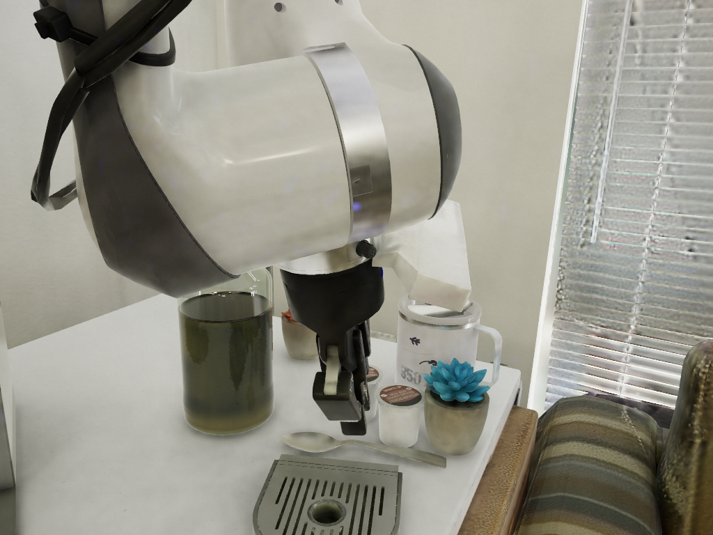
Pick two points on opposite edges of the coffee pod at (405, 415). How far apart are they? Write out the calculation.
Real span ≈ 4.0 cm
Edges: (378, 412), (420, 417)
Span in pixels = √((420 − 378)² + (417 − 412)²) = 42 px
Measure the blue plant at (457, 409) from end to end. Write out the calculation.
Real span ≈ 8.9 cm
Edges: (455, 358), (459, 455)
Span in pixels = √((459 − 455)² + (455 − 358)²) = 97 px
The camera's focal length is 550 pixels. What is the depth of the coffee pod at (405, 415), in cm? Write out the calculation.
Depth = focal length × real span ÷ span in pixels = 550 × 4.0 ÷ 42 = 52.4 cm
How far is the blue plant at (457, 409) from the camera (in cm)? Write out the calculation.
Depth = focal length × real span ÷ span in pixels = 550 × 8.9 ÷ 97 = 50.5 cm
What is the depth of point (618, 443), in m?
0.622
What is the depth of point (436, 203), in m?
0.267
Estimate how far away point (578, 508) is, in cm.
52.1
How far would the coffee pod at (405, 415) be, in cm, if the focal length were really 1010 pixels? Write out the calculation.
Depth = focal length × real span ÷ span in pixels = 1010 × 4.0 ÷ 42 = 96.2 cm
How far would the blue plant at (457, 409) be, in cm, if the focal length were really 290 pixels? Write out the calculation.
Depth = focal length × real span ÷ span in pixels = 290 × 8.9 ÷ 97 = 26.6 cm
